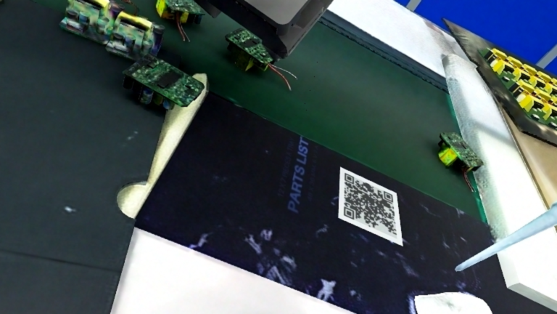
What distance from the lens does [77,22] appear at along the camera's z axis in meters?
0.297

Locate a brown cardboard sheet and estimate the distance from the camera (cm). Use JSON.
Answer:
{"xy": [544, 158], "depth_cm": 52.2}

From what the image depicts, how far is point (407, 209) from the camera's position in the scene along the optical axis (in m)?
0.339

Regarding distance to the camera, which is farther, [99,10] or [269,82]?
[269,82]

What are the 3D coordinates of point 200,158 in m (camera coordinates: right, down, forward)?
(-0.054, 0.001, 0.274)

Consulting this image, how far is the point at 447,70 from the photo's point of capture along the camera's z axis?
24.47 inches

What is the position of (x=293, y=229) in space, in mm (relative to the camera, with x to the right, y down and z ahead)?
(10, 49, 267)

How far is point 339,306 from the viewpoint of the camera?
0.241 meters

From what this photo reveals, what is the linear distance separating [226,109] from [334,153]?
102 millimetres

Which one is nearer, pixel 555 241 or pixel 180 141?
pixel 180 141

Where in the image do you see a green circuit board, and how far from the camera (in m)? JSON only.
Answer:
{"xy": [167, 86], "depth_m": 0.274}

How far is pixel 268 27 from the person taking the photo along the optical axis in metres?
0.256

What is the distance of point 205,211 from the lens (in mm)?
246

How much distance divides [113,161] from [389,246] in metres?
0.203

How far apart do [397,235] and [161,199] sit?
0.599ft

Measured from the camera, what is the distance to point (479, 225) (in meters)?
0.371

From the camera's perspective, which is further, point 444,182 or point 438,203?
point 444,182

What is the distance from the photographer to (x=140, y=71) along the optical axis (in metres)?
0.271

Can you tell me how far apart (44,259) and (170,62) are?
0.192 metres
